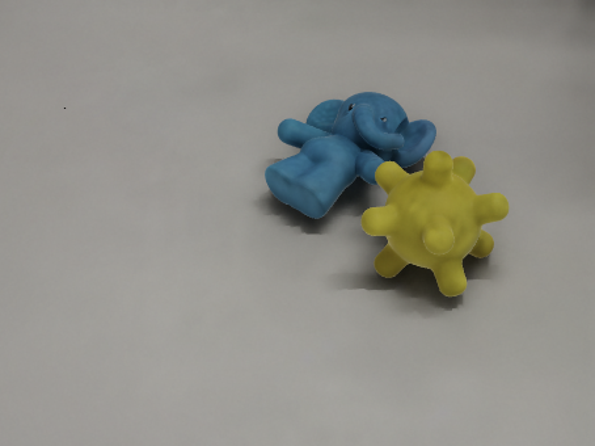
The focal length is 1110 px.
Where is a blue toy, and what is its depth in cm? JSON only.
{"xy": [334, 162], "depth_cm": 59.9}
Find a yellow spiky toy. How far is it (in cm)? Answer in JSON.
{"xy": [427, 222], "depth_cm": 53.5}
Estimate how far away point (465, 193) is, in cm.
54.3
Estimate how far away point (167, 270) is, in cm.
59.8
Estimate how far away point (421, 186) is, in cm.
54.2
